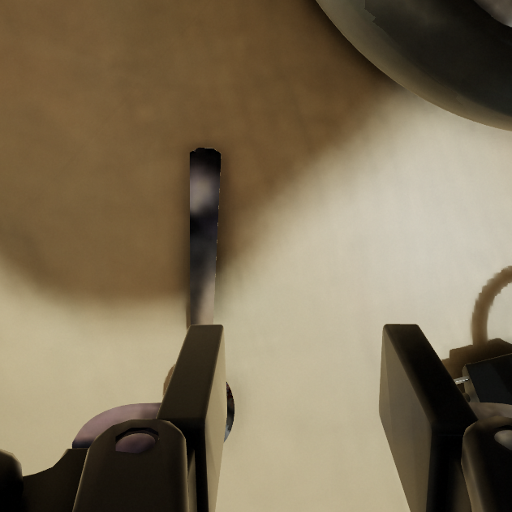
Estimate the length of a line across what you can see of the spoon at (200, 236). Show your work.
Physical size ≈ 1.2 cm
Opposite edges: (190, 236), (217, 236)
Size in pixels = 217 - 190 = 27 px
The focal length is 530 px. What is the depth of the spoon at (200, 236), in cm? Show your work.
Depth = focal length × physical size / size in pixels = 530 × 1.2 / 27 = 23.6 cm
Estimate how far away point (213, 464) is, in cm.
8.4
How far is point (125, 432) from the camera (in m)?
0.067
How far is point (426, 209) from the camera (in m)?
0.230
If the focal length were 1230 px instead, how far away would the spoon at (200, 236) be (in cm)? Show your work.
Depth = focal length × physical size / size in pixels = 1230 × 1.2 / 27 = 54.7 cm
